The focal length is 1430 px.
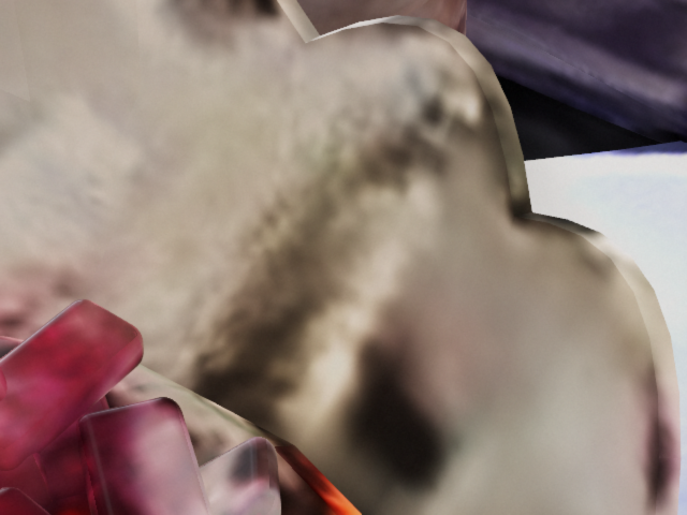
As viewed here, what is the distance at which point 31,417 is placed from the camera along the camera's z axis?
21.2 centimetres

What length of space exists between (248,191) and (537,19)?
18.8 centimetres

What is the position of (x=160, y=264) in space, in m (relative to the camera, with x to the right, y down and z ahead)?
(-0.032, 0.001, 0.247)

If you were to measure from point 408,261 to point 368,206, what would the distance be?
11 millimetres

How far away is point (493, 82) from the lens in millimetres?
211

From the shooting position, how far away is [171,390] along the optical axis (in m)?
0.24

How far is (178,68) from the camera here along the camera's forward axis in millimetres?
231

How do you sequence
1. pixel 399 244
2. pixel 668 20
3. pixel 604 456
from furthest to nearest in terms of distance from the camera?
pixel 668 20 > pixel 399 244 > pixel 604 456

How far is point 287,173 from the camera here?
0.767 feet

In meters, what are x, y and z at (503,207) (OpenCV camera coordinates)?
(0.024, -0.007, 0.211)

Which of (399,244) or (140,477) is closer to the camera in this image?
(140,477)

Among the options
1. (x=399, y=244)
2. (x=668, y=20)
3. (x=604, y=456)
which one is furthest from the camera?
(x=668, y=20)

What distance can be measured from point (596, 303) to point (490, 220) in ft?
0.08

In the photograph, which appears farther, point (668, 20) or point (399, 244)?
point (668, 20)

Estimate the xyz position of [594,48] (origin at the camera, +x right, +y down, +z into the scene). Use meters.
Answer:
(0.070, -0.058, 0.398)

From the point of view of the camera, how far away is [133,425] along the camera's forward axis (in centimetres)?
21.8

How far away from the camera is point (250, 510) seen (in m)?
0.21

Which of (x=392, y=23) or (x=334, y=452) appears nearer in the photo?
(x=392, y=23)

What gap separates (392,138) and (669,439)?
2.58 inches

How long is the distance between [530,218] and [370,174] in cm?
3.2

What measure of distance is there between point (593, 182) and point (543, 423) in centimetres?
17.3

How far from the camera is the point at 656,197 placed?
37.2cm

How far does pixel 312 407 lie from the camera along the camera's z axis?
0.24 metres
